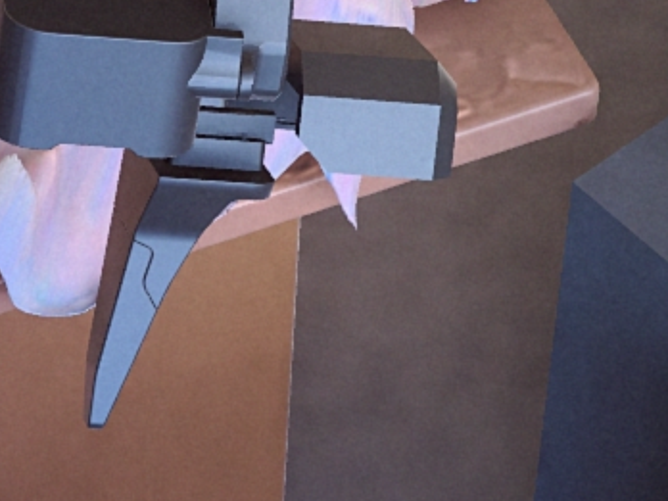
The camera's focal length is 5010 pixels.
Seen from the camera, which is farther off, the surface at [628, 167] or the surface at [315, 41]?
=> the surface at [628, 167]
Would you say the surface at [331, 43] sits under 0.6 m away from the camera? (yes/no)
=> no
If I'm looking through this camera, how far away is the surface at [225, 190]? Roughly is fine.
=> 1.2 m
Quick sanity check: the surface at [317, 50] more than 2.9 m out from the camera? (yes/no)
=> no
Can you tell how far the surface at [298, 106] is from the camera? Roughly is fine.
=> 1.2 m
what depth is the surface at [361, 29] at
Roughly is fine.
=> 1.2 m
